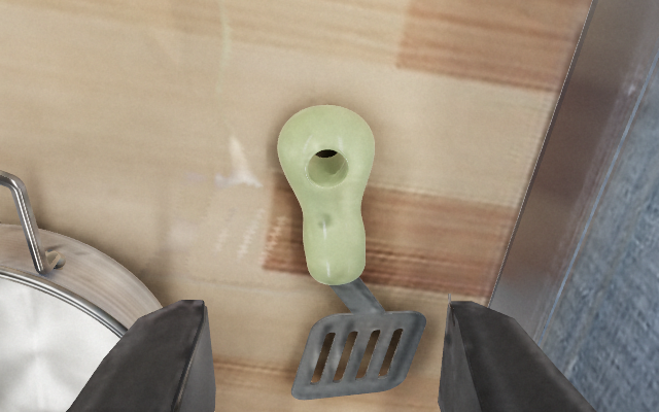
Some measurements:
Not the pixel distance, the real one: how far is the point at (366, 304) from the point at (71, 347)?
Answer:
They're about 8.7 cm apart.
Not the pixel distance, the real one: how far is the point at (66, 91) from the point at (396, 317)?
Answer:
They're about 10.2 cm apart.
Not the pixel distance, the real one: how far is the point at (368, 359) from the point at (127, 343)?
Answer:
They're about 9.8 cm apart.
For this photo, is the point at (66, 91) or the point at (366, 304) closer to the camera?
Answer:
It's the point at (66, 91).
